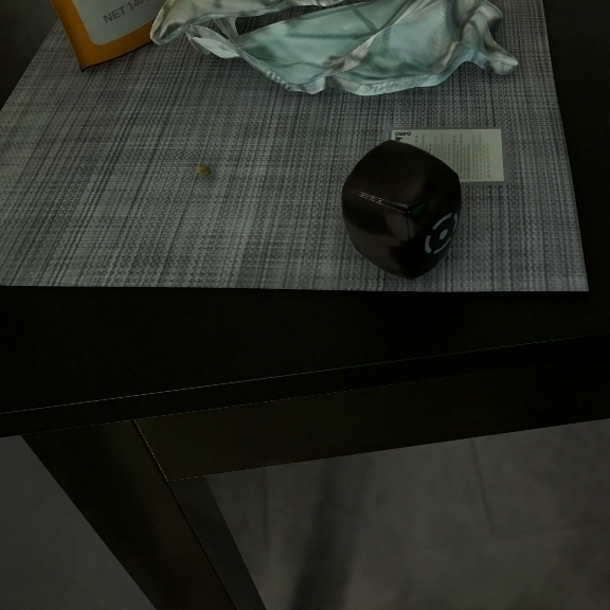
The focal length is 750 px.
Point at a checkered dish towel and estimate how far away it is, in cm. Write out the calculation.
Position in the image: (404, 36)
Opposite edges: (193, 47), (501, 47)
Span in the image = 501 - 193 = 308 px
True span ≈ 19.3 cm
Depth = focal length · true span / span in the image = 750 · 19.3 / 308 = 47.0 cm
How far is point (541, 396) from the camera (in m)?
0.380
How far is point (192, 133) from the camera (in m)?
0.428
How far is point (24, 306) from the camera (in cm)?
34.6
